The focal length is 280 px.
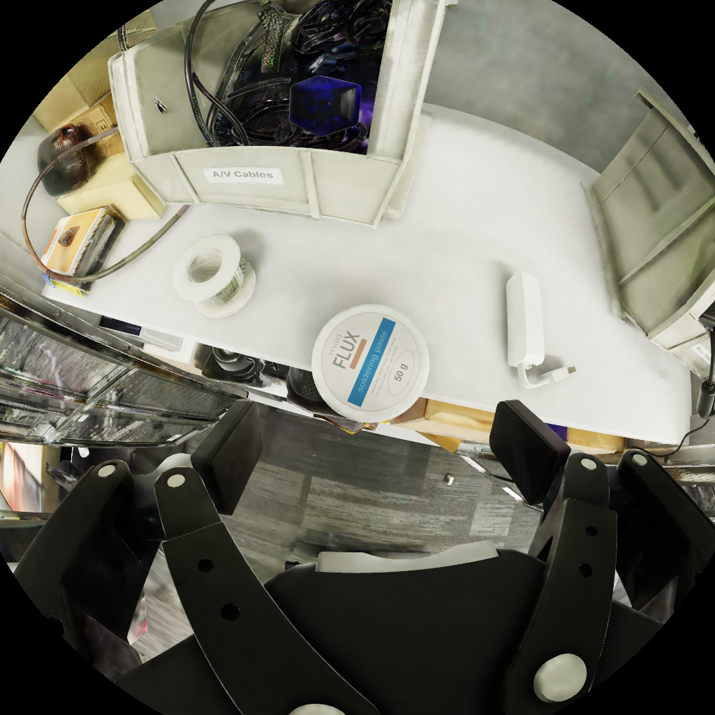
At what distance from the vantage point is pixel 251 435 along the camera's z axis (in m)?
0.086

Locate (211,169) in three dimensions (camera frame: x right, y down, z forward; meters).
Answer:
(-0.095, -0.122, 0.135)

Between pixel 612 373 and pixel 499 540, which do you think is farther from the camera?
pixel 499 540

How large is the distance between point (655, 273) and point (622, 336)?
0.073 m

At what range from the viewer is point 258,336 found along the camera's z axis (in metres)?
0.185

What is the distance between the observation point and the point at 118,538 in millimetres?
36

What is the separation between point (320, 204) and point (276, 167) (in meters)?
0.036

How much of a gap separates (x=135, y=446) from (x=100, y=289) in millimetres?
836

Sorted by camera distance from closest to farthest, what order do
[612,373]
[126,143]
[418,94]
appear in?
[418,94] < [126,143] < [612,373]

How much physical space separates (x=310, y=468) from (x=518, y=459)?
1.188 metres

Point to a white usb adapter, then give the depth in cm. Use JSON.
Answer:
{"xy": [530, 343], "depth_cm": 15.7}

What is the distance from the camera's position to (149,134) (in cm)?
11.5

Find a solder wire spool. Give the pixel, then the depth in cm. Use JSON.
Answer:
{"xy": [207, 257], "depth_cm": 17.3}

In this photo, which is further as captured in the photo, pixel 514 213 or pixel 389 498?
pixel 389 498

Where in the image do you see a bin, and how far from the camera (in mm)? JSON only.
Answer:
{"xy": [654, 273], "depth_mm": 144}

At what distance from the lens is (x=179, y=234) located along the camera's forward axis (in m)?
0.211

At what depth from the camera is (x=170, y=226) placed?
0.693ft

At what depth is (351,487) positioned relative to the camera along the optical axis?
112.6cm

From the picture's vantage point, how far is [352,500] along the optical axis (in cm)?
111.0

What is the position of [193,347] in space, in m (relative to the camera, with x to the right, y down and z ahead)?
(-0.288, -0.018, 0.435)
